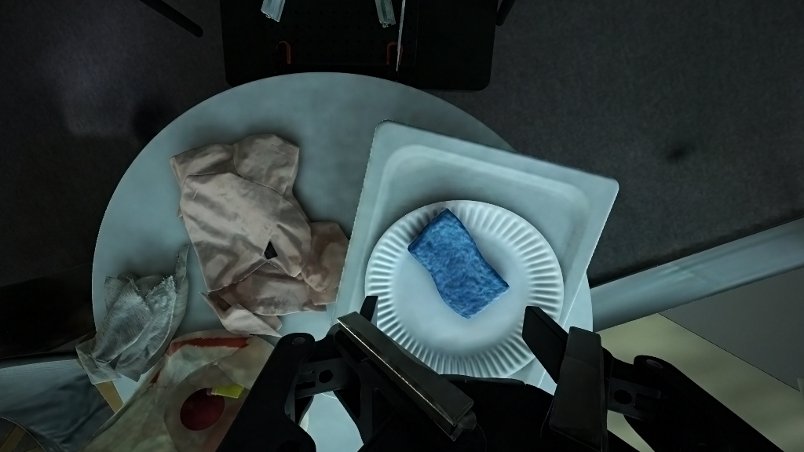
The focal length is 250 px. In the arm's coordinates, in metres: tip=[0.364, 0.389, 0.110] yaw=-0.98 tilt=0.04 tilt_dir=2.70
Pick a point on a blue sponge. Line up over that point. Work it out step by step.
Blue sponge: pixel (454, 245)
Going straight down, the gripper lands at: (435, 256)
Gap right in the image ≈ 0.019 m
Gap up in the image ≈ 0.014 m
Image right, in the arm's axes = (cos(yaw), sin(yaw)) = (cos(-0.98), sin(-0.98)) = (0.557, -0.830)
Image up, in the arm's axes = (-sin(yaw), cos(yaw)) = (0.830, 0.557)
Move = gap right * image right + gap up * image up = 0.019 * (0.557, -0.830) + 0.014 * (0.830, 0.557) = (0.022, -0.008) m
New position = tip + move = (0.364, 0.389) + (0.022, -0.008) = (0.386, 0.381) m
Length of the move = sqrt(0.022^2 + (-0.008)^2) = 0.023 m
Lined up to begin with (within 0.02 m)? 0.023 >= 0.02, so no
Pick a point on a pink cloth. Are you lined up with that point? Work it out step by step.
Pink cloth: pixel (242, 244)
Going straight down, the gripper lands at: (435, 256)
Gap right in the image ≈ -0.329 m
Gap up in the image ≈ -0.048 m (measured parallel to the ground, though from here the point appears above the landing spot)
Image right, in the arm's axes = (cos(yaw), sin(yaw)) = (cos(-0.98), sin(-0.98)) = (0.557, -0.830)
Image up, in the arm's axes = (-sin(yaw), cos(yaw)) = (0.830, 0.557)
Move = gap right * image right + gap up * image up = -0.329 * (0.557, -0.830) + (-0.048) * (0.830, 0.557) = (-0.223, 0.246) m
New position = tip + move = (0.364, 0.389) + (-0.223, 0.246) = (0.141, 0.635) m
Length of the move = sqrt((-0.223)^2 + 0.246^2) = 0.332 m
Lined up (within 0.02 m)? 0.332 >= 0.02, so no
